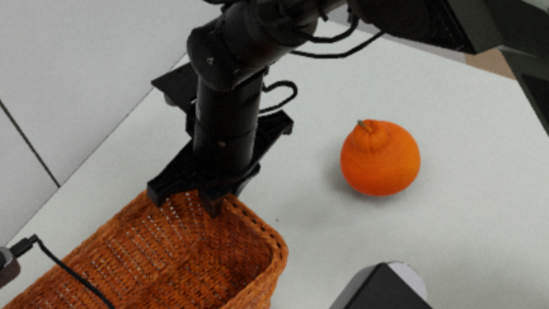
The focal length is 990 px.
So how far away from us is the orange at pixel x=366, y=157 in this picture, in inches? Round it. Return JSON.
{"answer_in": 41}

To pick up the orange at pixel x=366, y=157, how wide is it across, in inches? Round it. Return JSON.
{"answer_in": 3}

